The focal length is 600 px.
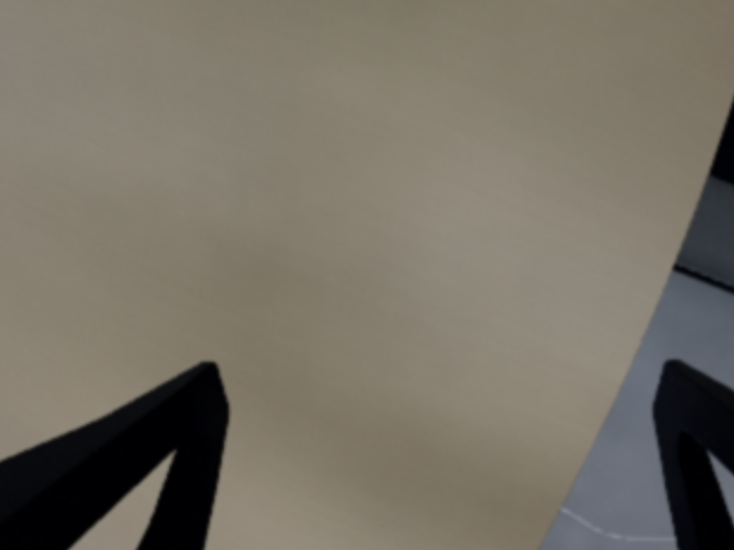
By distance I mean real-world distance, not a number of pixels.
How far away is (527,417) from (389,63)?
7.21 inches

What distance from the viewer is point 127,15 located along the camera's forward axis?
0.287 metres

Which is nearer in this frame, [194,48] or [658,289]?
[658,289]

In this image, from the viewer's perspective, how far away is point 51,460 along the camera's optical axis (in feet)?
0.231

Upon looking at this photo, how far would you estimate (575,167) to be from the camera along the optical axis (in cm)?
26.4

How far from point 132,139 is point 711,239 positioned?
780mm

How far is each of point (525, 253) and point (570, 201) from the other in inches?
1.29

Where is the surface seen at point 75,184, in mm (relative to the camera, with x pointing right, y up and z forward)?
(-160, 48, 298)

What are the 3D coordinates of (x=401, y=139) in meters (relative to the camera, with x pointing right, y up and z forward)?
(0.016, 0.063, 0.274)

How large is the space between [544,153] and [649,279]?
79 mm

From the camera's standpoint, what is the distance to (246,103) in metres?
0.282

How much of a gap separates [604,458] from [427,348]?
88.6 cm

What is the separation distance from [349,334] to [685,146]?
0.187 meters

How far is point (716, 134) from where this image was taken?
0.252 meters

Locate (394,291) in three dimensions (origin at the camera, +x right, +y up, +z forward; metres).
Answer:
(0.013, -0.008, 0.280)

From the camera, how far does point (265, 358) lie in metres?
0.291

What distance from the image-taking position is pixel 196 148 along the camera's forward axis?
287 mm

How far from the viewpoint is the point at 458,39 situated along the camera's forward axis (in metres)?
0.266

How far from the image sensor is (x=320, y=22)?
0.898 feet
